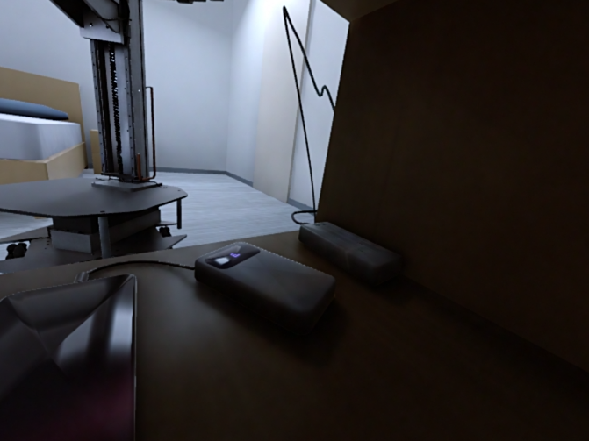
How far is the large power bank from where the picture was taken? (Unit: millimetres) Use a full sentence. Seen from the camera, the large power bank lies at a depth of 320 millimetres.
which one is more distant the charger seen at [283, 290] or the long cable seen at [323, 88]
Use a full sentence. Of the pair the charger seen at [283, 290] and the long cable seen at [323, 88], the one farther out is the long cable.
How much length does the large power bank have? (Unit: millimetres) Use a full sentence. The overall length of the large power bank works out to 152 millimetres.
